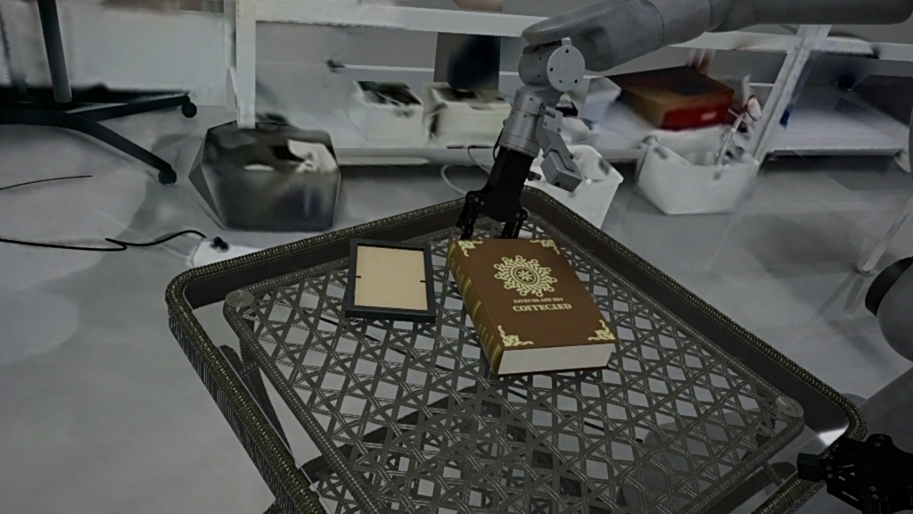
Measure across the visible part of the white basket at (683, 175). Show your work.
Physical size ≈ 34.6 cm
Edges: (689, 132), (727, 212)
Size in the image = sqrt((727 - 689)^2 + (212 - 132)^2) = 89 px
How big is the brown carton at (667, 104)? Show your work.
Physical size ≈ 62.1 cm
Edges: (582, 116), (732, 96)
Size in the image = sqrt((732 - 582)^2 + (116 - 96)^2) = 151 px
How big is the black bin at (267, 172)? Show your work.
Physical size ≈ 48.6 cm
Edges: (188, 175), (340, 175)
Size in the image = 340 - 188 = 152 px
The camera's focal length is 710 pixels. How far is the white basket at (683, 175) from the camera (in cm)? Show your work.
Depth = focal length * physical size / size in the image = 710 * 34.6 / 89 = 276.0 cm
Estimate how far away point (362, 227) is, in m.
1.030
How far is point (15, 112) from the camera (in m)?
2.170
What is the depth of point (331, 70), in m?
2.720
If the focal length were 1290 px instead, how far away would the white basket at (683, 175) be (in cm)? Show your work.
Depth = focal length * physical size / size in the image = 1290 * 34.6 / 89 = 501.5 cm
